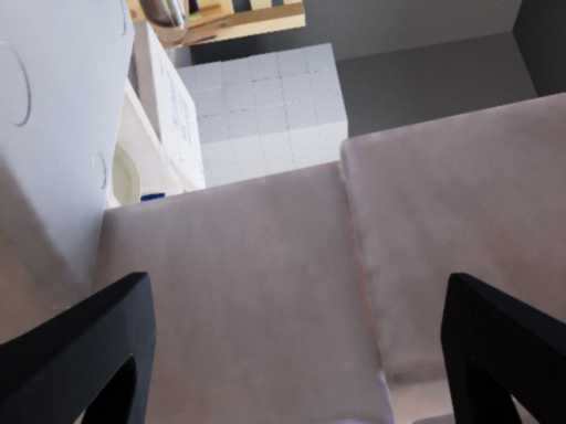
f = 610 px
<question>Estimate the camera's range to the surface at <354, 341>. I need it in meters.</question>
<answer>0.296 m</answer>
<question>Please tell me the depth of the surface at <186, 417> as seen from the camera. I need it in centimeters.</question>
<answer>29.0 cm</answer>
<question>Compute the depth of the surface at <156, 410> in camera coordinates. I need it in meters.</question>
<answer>0.294 m</answer>
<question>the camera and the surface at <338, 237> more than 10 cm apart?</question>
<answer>Yes</answer>
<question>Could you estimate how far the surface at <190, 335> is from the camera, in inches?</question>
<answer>12.1 in</answer>
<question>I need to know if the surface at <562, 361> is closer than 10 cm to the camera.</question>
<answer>Yes</answer>
